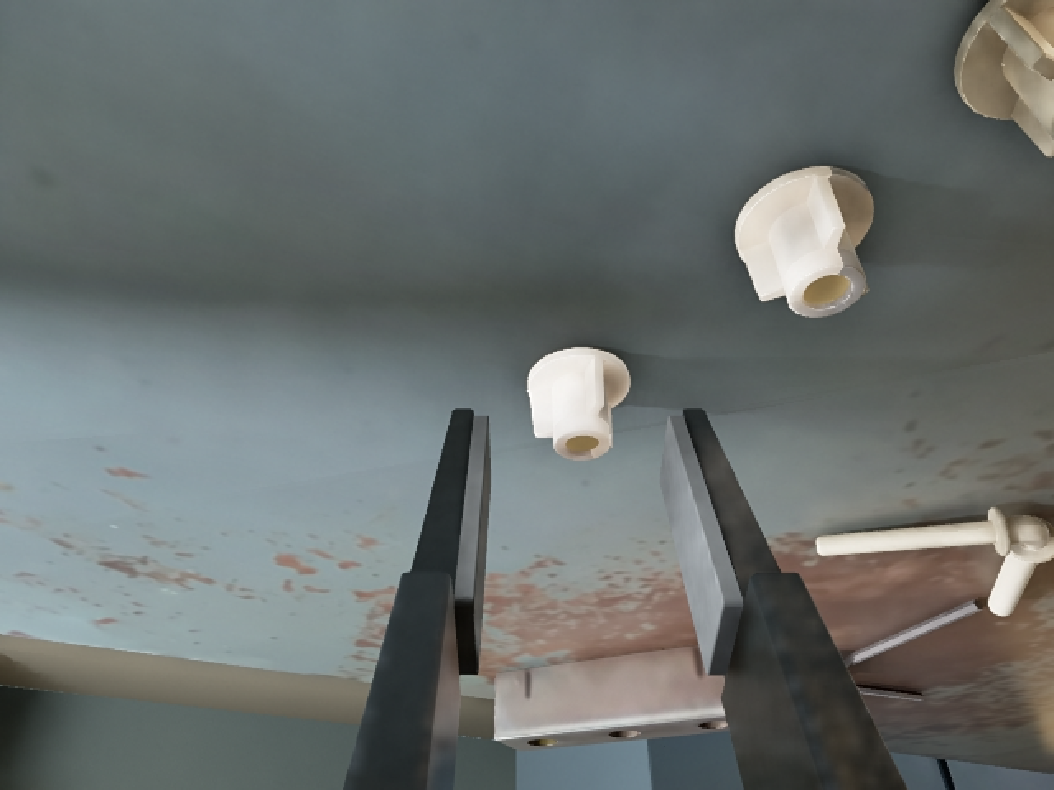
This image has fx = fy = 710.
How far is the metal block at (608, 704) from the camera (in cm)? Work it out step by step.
Actual span ≈ 3.9 cm
Endpoints: (604, 657), (612, 741)
Apparent span = √((612 − 604)² + (741 − 657)²) = 84 px
Depth = focal length × actual span / apparent span = 710 × 3.9 / 84 = 33.0 cm
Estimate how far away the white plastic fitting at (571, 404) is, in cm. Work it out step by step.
Actual span ≈ 2.4 cm
Endpoints: (558, 452), (588, 349)
Apparent span = √((588 − 558)² + (452 − 349)²) = 107 px
Depth = focal length × actual span / apparent span = 710 × 2.4 / 107 = 15.9 cm
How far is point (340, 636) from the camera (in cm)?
31.2
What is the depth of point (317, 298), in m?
0.15
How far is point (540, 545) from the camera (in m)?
0.24
